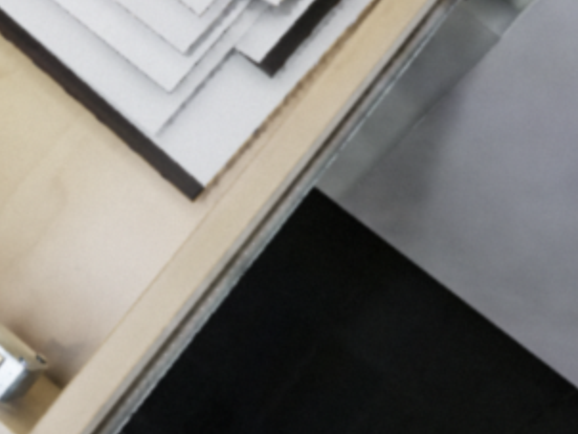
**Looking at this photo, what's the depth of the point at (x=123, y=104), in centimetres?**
28.9 centimetres

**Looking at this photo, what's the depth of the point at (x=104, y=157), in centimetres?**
29.8 centimetres

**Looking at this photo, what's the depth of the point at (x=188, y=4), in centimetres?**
28.6 centimetres

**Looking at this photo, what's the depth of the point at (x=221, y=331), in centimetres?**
98.6 centimetres

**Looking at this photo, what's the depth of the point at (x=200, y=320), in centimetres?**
25.5 centimetres

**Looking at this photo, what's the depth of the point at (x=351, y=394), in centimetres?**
98.9 centimetres

